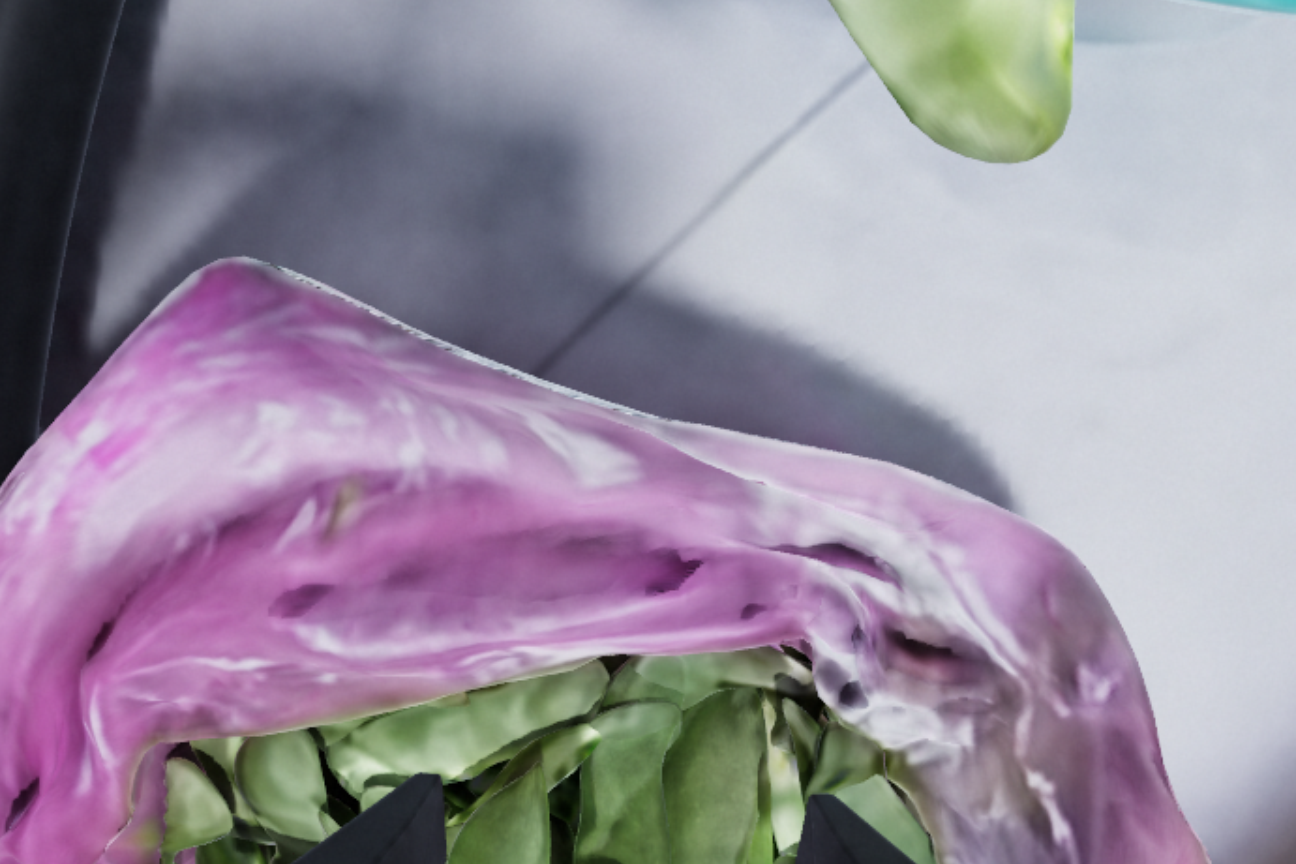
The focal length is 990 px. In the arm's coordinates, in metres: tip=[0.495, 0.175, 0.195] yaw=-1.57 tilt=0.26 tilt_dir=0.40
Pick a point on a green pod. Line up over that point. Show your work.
Green pod: at (724, 818)
Spot straight below the gripper: (689, 560)
Gap right in the picture ≈ 0.016 m
Gap up in the picture ≈ -0.074 m
Picture right, in the arm's axes = (cos(yaw), sin(yaw)) = (cos(-1.57), sin(-1.57)) = (0.001, -1.000)
Picture up, in the arm's axes = (-sin(yaw), cos(yaw)) = (1.000, 0.001)
Move = gap right · picture right + gap up · picture up = 0.016 · (0.001, -1.000) + (-0.074) · (1.000, 0.001) = (-0.074, -0.016) m
New position = tip + move = (0.495, 0.175) + (-0.074, -0.016) = (0.421, 0.159) m
Distance to move = √((-0.074)² + (-0.016)²) = 0.076 m
Lined up before the move (within 0.02 m)? 0.076 ≥ 0.02, so no
